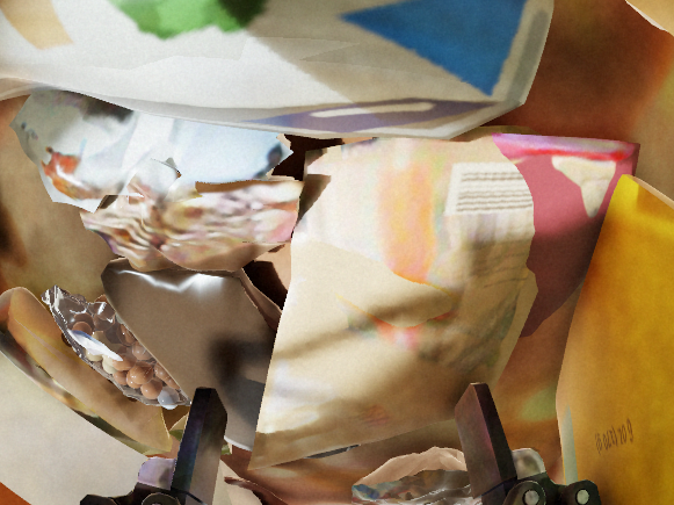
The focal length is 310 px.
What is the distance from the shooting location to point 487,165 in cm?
6.5

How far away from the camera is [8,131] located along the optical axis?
64mm

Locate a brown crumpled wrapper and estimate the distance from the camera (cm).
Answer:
[223,228], 5.8 cm

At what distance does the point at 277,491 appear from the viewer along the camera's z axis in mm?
227

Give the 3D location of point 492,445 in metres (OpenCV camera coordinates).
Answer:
(0.047, 0.056, 0.072)

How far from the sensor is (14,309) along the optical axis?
82 mm

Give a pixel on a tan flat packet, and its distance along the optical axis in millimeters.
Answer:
[381,240], 67 millimeters

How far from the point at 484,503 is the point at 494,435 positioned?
0.98 inches

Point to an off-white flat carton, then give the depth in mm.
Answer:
(62, 445), 76 mm

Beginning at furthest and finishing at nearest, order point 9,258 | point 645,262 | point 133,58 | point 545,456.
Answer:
point 545,456 > point 9,258 > point 645,262 > point 133,58

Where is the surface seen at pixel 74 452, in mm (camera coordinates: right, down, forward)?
(-109, 83, 79)

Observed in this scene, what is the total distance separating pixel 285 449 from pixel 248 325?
0.046 meters

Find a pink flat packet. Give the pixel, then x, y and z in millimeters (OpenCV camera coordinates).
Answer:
(564, 222), at (66, -9, 74)

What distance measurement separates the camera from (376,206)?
0.065m

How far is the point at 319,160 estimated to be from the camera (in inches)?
2.46

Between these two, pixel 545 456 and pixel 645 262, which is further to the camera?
pixel 545 456

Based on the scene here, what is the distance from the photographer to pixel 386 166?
63mm

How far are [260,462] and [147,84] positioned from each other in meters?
0.108

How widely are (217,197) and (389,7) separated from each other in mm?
43

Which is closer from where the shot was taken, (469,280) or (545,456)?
(469,280)

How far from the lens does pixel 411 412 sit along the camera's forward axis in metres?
0.098
